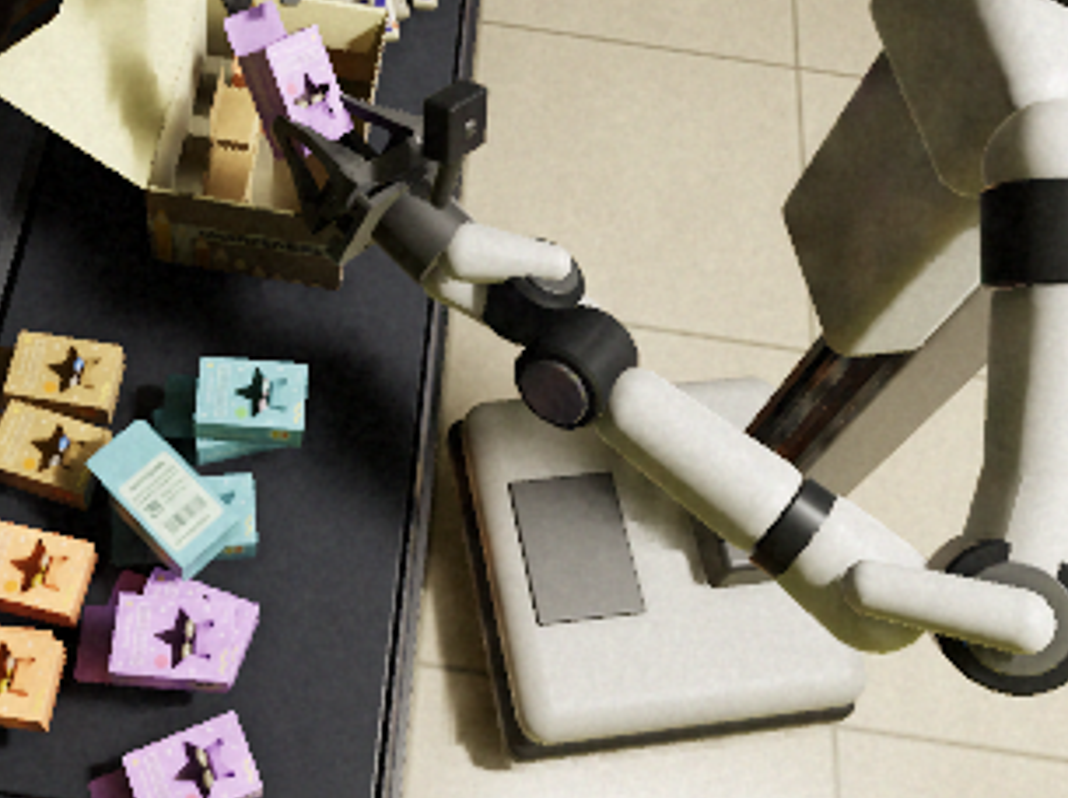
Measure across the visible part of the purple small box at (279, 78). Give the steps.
True size: about 5.9 cm
Endpoints: (249, 90), (328, 60)
Apparent size = sqrt((328 - 249)^2 + (90 - 60)^2) = 85 px
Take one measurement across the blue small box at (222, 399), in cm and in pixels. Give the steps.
True size: about 10.6 cm
Endpoints: (164, 395), (304, 405)
Apparent size = sqrt((304 - 164)^2 + (405 - 395)^2) = 140 px
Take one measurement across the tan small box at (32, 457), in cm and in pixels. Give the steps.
True size: about 5.9 cm
Endpoints: (22, 489), (48, 409)
Apparent size = sqrt((48 - 22)^2 + (489 - 409)^2) = 84 px
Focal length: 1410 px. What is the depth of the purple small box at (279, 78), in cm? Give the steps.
Distance from the camera = focal length * true size / apparent size = 1410 * 5.9 / 85 = 97.9 cm
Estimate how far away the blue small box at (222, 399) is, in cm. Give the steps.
Distance from the camera = focal length * true size / apparent size = 1410 * 10.6 / 140 = 106.8 cm
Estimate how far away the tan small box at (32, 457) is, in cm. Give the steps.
Distance from the camera = focal length * true size / apparent size = 1410 * 5.9 / 84 = 99.0 cm
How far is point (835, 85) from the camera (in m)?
2.620
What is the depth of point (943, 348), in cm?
134.6
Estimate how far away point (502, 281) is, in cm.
91.0
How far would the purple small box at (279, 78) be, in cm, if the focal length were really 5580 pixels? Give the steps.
Distance from the camera = focal length * true size / apparent size = 5580 * 5.9 / 85 = 387.3 cm
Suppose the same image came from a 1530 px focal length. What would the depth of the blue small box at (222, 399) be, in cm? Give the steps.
Distance from the camera = focal length * true size / apparent size = 1530 * 10.6 / 140 = 115.8 cm
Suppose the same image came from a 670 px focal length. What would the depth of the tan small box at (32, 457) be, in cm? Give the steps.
Distance from the camera = focal length * true size / apparent size = 670 * 5.9 / 84 = 47.1 cm
